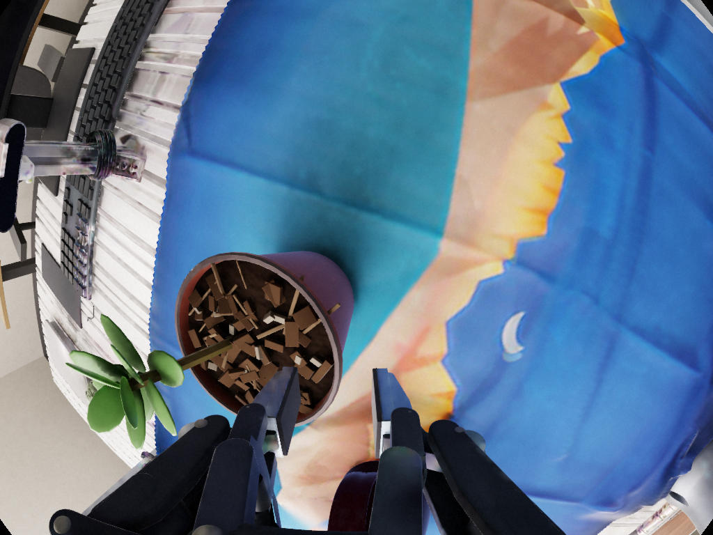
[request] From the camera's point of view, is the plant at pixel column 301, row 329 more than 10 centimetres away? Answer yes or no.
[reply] yes
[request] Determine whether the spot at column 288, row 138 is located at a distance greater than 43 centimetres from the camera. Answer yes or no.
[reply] no
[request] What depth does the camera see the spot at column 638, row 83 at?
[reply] Roughly 14.6 centimetres.
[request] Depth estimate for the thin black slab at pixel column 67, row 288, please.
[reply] Somewhere near 35.7 centimetres.
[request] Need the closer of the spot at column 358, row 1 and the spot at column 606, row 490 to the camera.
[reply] The spot at column 358, row 1 is the nearer one.
